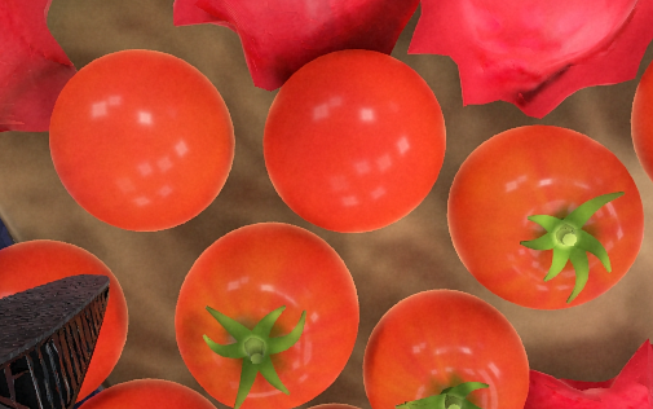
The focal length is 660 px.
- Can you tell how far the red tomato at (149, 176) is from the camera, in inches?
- 8.0 in
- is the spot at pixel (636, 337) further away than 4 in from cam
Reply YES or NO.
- YES
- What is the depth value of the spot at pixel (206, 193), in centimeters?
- 21.8 cm
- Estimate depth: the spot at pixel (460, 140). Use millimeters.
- 253 mm
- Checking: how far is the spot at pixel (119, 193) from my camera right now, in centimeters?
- 20.5 cm
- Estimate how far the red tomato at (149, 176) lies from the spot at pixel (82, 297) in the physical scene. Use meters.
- 0.049 m
